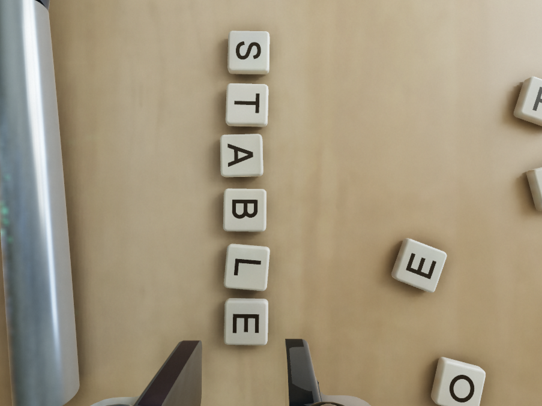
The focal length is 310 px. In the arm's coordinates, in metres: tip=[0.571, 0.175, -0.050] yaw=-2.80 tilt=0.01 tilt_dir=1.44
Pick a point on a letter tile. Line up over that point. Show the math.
Letter tile: at (237, 159)
Where the gripper would land: (251, 330)
Gap right in the picture ≈ -0.007 m
Gap up in the picture ≈ 0.074 m
Picture right, in the arm's axes = (cos(yaw), sin(yaw)) = (cos(-2.80), sin(-2.80)) = (-0.942, -0.335)
Picture up, in the arm's axes = (-sin(yaw), cos(yaw)) = (0.335, -0.942)
Move = gap right × picture right + gap up × picture up = -0.007 × (-0.942, -0.335) + 0.074 × (0.335, -0.942) = (0.031, -0.067) m
Goal = tip + move = (0.571, 0.175) + (0.031, -0.067) = (0.602, 0.108) m
Distance to move = √(0.031² + (-0.067)²) = 0.074 m
Lined up before moving (within 0.02 m)? 0.074 ≥ 0.02, so no
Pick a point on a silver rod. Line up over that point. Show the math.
Silver rod: at (34, 102)
Where the gripper would land: (251, 330)
Gap right in the picture ≈ -0.082 m
Gap up in the picture ≈ 0.093 m
Picture right, in the arm's axes = (cos(yaw), sin(yaw)) = (cos(-2.80), sin(-2.80)) = (-0.942, -0.335)
Picture up, in the arm's axes = (-sin(yaw), cos(yaw)) = (0.335, -0.942)
Move = gap right × picture right + gap up × picture up = -0.082 × (-0.942, -0.335) + 0.093 × (0.335, -0.942) = (0.108, -0.060) m
Goal = tip + move = (0.571, 0.175) + (0.108, -0.060) = (0.679, 0.115) m
Distance to move = √(0.108² + (-0.060)²) = 0.124 m
Lined up before moving (within 0.02 m)? 0.124 ≥ 0.02, so no
